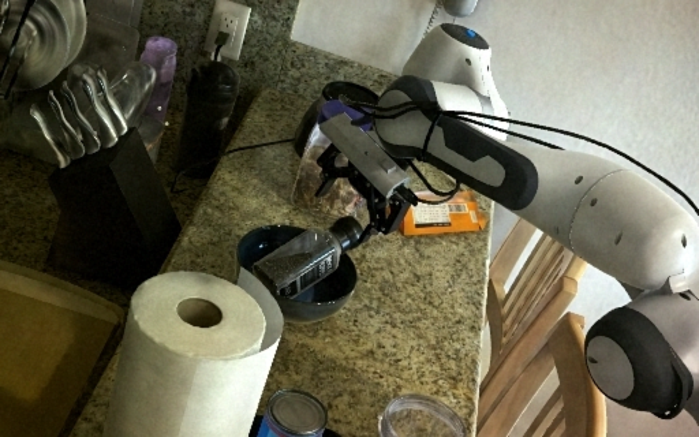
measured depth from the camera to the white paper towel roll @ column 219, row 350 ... 1.08 metres
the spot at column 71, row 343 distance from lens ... 1.56 metres
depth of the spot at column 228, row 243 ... 1.73 metres
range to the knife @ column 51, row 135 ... 1.65 metres
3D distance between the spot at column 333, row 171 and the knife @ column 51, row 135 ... 0.44 metres
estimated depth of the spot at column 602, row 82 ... 2.11 metres
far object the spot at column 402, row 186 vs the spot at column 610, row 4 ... the spot at column 610, row 4
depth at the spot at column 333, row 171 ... 1.56 metres
